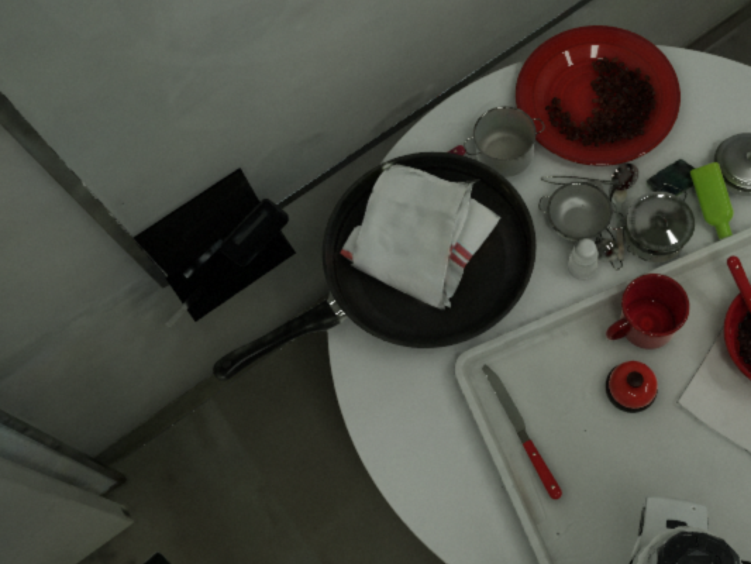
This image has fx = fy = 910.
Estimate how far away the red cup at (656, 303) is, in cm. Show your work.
True size ≈ 11.2 cm
Edge pixels: (636, 346), (669, 276)
Size in pixels = √((669 − 636)² + (346 − 276)²) = 77 px
Depth = focal length × true size / size in pixels = 910 × 11.2 / 77 = 132.4 cm
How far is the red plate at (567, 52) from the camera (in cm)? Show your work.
True size ≈ 25.9 cm
Edge pixels: (515, 95), (680, 95)
Size in pixels = 680 − 515 = 165 px
Depth = focal length × true size / size in pixels = 910 × 25.9 / 165 = 142.8 cm
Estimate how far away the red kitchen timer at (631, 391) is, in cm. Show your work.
True size ≈ 7.2 cm
Edge pixels: (631, 360), (631, 413)
Size in pixels = 413 − 360 = 53 px
Depth = focal length × true size / size in pixels = 910 × 7.2 / 53 = 123.6 cm
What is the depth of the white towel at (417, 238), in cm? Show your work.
True size ≈ 17.8 cm
Edge pixels: (393, 287), (447, 180)
Size in pixels = √((447 − 393)² + (287 − 180)²) = 120 px
Depth = focal length × true size / size in pixels = 910 × 17.8 / 120 = 135.0 cm
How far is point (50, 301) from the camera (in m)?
1.427
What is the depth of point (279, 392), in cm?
206.9
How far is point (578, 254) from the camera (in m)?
1.294
